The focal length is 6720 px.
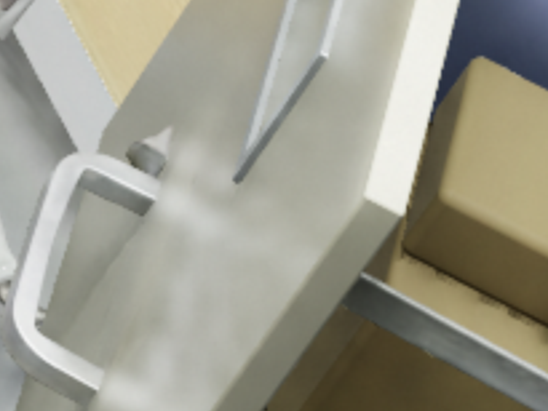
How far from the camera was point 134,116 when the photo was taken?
206.0cm

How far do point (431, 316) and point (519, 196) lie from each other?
0.835 feet

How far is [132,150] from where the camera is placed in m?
1.963

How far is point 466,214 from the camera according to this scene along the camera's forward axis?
6.391ft

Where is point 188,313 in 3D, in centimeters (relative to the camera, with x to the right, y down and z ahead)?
(-2.3, 2.9, 180.4)

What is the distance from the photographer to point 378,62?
1721mm

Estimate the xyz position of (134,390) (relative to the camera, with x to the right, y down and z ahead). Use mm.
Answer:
(-38, 50, 1824)

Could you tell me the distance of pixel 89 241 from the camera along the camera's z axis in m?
2.025

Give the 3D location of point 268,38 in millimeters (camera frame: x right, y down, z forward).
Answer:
(-1, -47, 1897)

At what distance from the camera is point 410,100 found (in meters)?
1.685

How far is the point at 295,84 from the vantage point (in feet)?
5.924

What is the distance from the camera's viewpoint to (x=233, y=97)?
1.905 m

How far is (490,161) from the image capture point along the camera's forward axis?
1.964 metres
